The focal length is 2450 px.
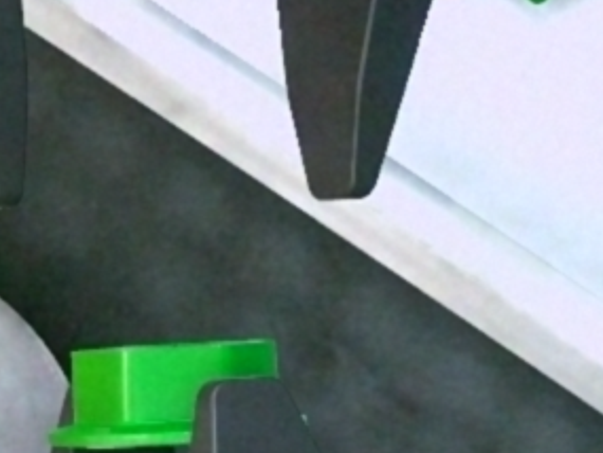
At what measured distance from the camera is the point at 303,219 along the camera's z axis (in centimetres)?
60.1

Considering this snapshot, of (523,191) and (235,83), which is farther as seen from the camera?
(523,191)

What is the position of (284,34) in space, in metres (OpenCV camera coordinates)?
(-0.002, -0.027, 0.344)

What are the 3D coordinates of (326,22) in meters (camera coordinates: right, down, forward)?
(0.003, -0.028, 0.335)

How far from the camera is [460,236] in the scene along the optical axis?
48.3 centimetres

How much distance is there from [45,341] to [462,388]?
0.101 metres

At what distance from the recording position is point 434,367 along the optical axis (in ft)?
1.950

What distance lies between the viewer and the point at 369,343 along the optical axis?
1.950ft

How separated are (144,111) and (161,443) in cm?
30.4

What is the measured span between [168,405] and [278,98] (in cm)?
18.4

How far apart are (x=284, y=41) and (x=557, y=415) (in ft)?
0.878

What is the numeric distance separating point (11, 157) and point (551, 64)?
325 millimetres

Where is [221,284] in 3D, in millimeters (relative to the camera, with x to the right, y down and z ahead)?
(-20, 14, 595)

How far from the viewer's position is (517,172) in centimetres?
60.2

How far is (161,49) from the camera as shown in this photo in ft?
1.600

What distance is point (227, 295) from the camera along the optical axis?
59.5cm

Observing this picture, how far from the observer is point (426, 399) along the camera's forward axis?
592 millimetres

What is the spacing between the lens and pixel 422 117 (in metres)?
0.604

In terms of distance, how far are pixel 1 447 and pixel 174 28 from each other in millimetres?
101
